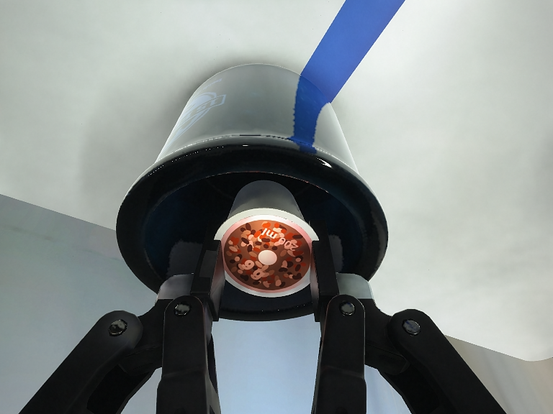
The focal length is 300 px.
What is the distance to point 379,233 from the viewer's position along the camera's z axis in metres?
0.110

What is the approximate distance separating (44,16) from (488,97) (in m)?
0.232

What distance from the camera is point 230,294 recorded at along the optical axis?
15.3cm

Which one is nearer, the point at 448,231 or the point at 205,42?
the point at 205,42

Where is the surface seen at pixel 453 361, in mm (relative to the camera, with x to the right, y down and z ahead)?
(49, 43, 83)

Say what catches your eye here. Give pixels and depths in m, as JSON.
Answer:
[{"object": "small white cup", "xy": [279, 232], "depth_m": 0.118}]

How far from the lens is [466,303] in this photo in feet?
1.063

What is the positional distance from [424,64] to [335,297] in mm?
134

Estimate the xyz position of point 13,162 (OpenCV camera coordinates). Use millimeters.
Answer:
(-171, -29, 196)

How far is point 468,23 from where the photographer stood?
0.146 m

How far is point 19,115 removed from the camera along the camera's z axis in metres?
0.174

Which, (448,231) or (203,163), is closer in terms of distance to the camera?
(203,163)

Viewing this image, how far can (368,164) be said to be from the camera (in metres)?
0.201

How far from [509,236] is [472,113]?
0.441 ft

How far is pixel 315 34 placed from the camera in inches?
5.83

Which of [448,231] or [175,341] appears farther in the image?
[448,231]

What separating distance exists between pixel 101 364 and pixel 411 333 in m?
0.088

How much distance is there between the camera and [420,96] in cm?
17.0
